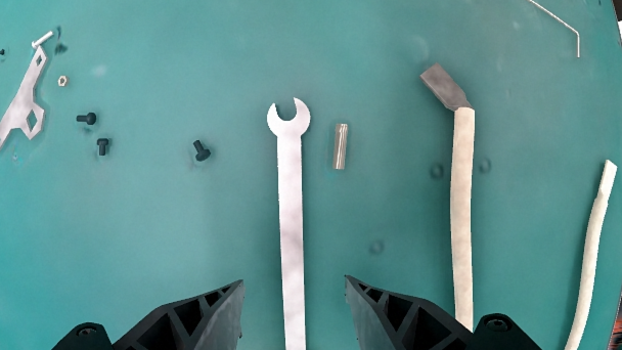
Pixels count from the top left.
Relative to where the gripper currently aims, the silver open end wrench at (295,324) lies 0.1 cm left and 2.7 cm down.
The move that takes the tool tip to the small metal cylinder at (339,133), in its own frame, is 1.8 cm right, 5.9 cm up and 2.6 cm forward.
In the eye-in-hand camera, the up/down gap between the gripper's aim and the white cable at (600,206) is 3.1 cm up.
In the wrist view, the vertical jog that puts the tool tip in line with the silver metal bracket at (27,99) is 8.8 cm up.
The white cable at (600,206) is positioned to the gripper's right.
To face the spot at (294,118) head-on, the hand should translate 0.0 cm left and 6.5 cm up.
In the eye-in-hand camera, the up/down gap between the gripper's aim and the spot at (14,98) is 9.0 cm up.
In the gripper's forward direction, the gap from the tips to the silver open end wrench at (295,324) measures 2.5 cm.
